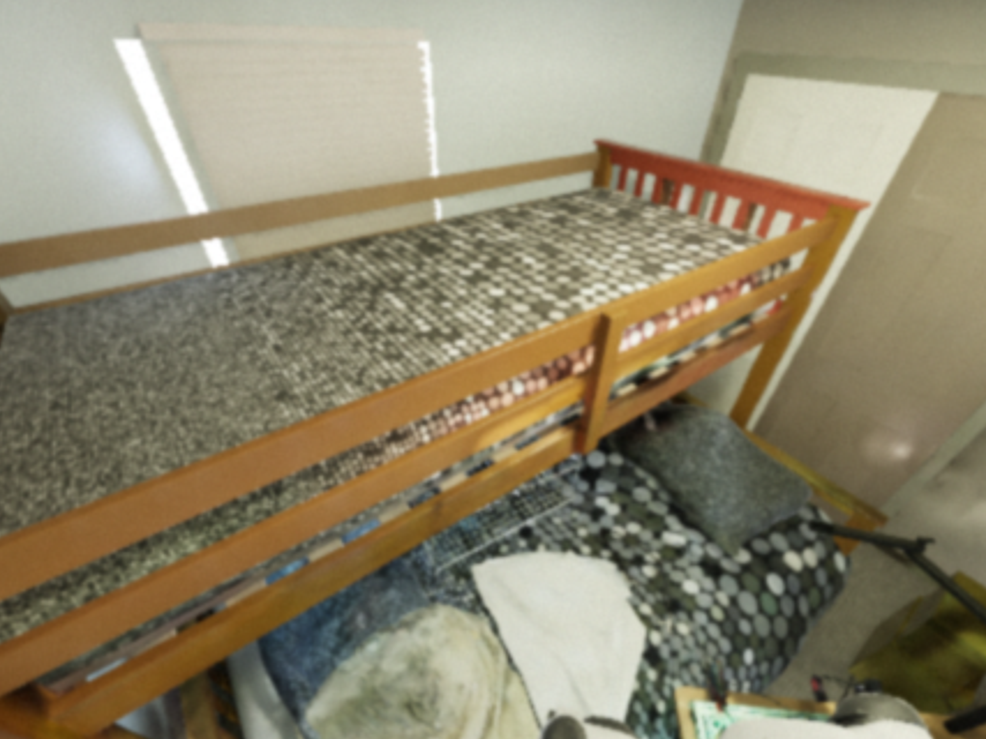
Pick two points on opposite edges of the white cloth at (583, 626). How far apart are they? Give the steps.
Physical span ~ 41.6 cm
Endpoints: (512, 660), (630, 605)
Span in pixels = sqrt((630 - 512)**2 + (660 - 605)**2) = 130 px
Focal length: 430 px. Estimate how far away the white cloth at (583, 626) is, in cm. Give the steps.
Depth = focal length * physical span / span in pixels = 430 * 41.6 / 130 = 137.6 cm
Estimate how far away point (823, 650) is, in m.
2.05
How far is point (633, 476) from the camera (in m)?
1.84
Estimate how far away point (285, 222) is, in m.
1.32
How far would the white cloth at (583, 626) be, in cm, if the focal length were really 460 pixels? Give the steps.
Depth = focal length * physical span / span in pixels = 460 * 41.6 / 130 = 147.2 cm
